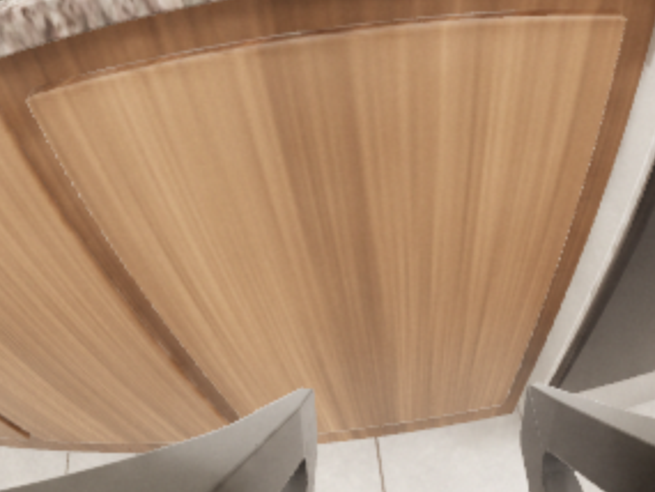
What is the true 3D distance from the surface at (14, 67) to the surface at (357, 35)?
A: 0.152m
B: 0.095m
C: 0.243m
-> C
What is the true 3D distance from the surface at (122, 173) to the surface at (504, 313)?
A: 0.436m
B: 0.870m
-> A
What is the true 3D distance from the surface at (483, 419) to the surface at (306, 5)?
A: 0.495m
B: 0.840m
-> B
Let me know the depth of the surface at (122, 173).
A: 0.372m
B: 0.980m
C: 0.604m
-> A
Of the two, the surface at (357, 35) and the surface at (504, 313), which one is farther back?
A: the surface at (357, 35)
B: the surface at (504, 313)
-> B
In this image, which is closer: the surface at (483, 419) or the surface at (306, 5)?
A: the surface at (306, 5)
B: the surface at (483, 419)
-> A
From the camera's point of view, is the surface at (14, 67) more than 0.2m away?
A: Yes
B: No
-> A
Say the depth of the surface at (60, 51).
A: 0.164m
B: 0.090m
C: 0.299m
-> C
